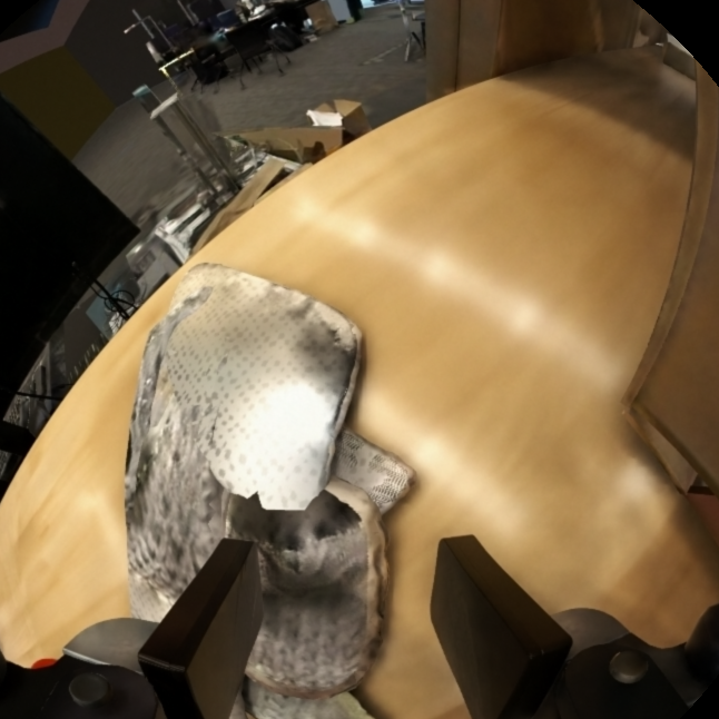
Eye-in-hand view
Give me the depth of the surface at (364, 622).
A: 11.6 cm
B: 7.3 cm
B
What is the distance between the camera and the surface at (303, 269)?
A: 13.7 cm
B: 6.6 cm
A
Which one is closer up, the surface at (193, 627) or the surface at (115, 345)?
A: the surface at (193, 627)
B: the surface at (115, 345)
A
